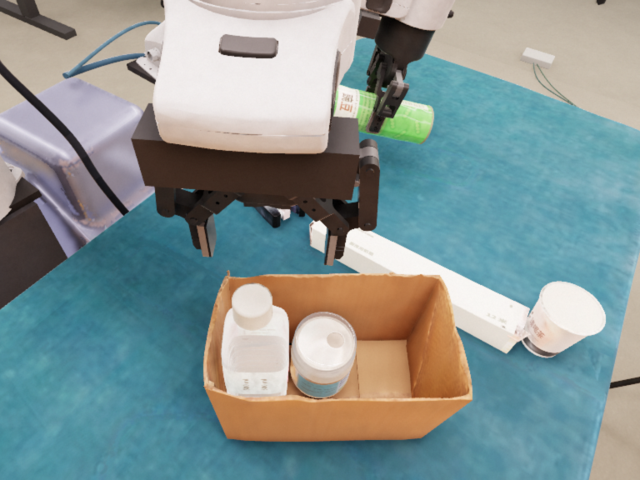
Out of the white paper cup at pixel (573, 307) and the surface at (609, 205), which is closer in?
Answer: white paper cup at pixel (573, 307)
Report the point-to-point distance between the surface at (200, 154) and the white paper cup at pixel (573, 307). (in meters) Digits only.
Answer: 0.565
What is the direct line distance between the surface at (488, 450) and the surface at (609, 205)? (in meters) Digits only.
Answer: 0.519
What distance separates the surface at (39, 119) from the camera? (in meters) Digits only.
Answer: 0.772
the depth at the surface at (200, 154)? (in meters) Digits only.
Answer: 0.179
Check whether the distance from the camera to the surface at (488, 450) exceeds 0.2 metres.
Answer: Yes
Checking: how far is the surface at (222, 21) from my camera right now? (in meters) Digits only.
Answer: 0.169
